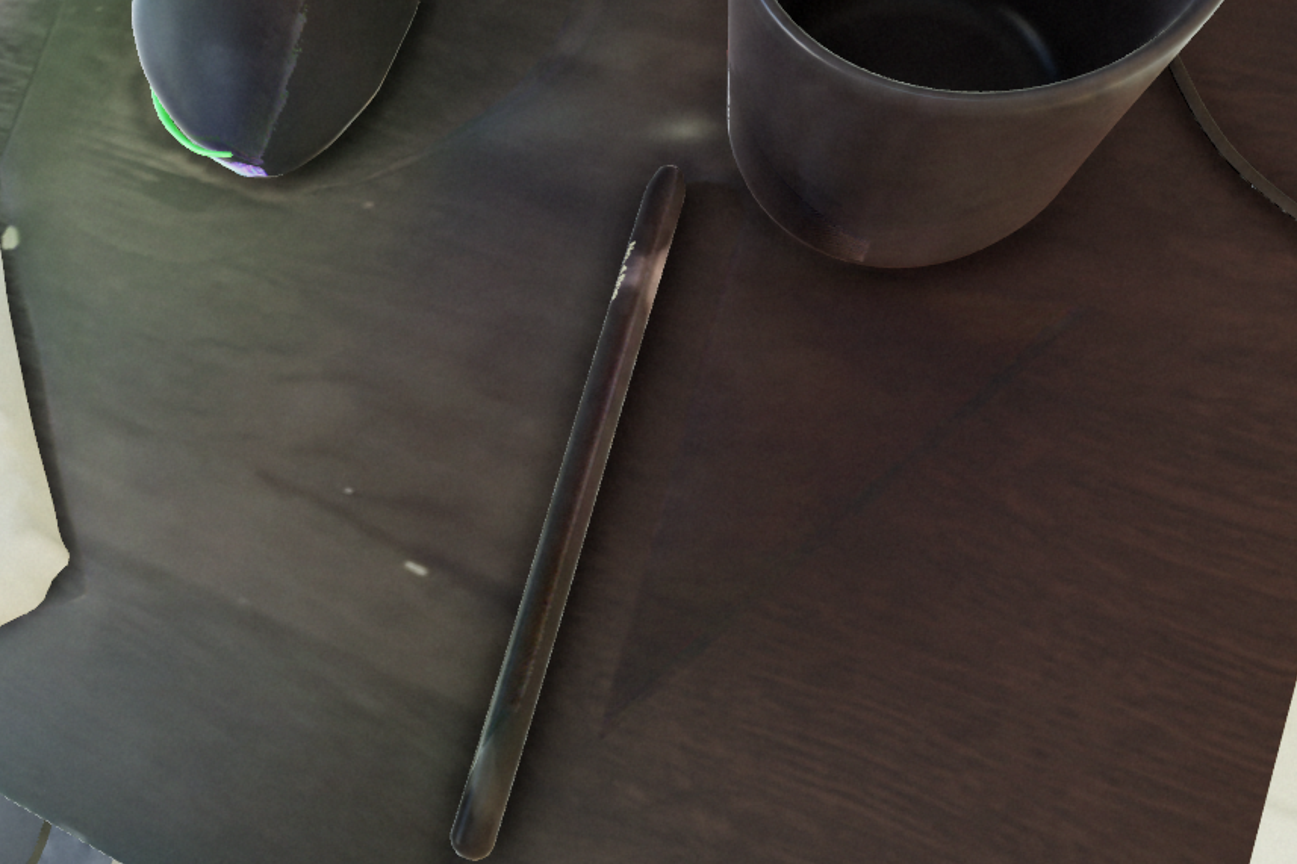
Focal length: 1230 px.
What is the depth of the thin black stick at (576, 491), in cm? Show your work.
True span ~ 15.4 cm
Edge pixels: (466, 859), (674, 166)
Apparent span = sqrt((674 - 466)**2 + (859 - 166)**2) = 724 px
Distance = focal length * true span / apparent span = 1230 * 15.4 / 724 = 26.2 cm
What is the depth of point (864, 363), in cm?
26.9
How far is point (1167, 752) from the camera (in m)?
0.24
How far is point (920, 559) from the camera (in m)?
0.26
